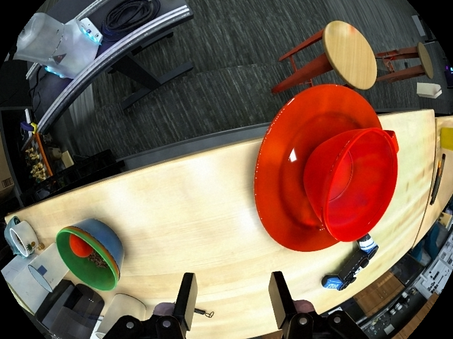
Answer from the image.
(1) Looking at the image, is the game controller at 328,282 situated on the gripper's left or right?
Solution: Right.
(2) to reach the dark water bottle at 85,295 the gripper should move how much each direction in its frame
Solution: 13.1 inches to the left, 9.4 inches down and 2.7 inches forward.
(3) Is the green bowl at 82,266 leftward or rightward of the gripper?
Solution: Left.
(4) In which lateral direction, left or right, does the blue bowl at 110,244 sit relative to the gripper?
Solution: Left.
(5) Along the approach direction, how far is the game controller past the fingertips?
Solution: About 4.9 inches.
(6) Which way, and how far, should the hand shift sideways to be centered on the red cup at 355,166?
Solution: 7.9 inches to the right.
(7) Am I supposed to move up or down in my camera frame to point at the green bowl at 82,266?
Solution: Down.
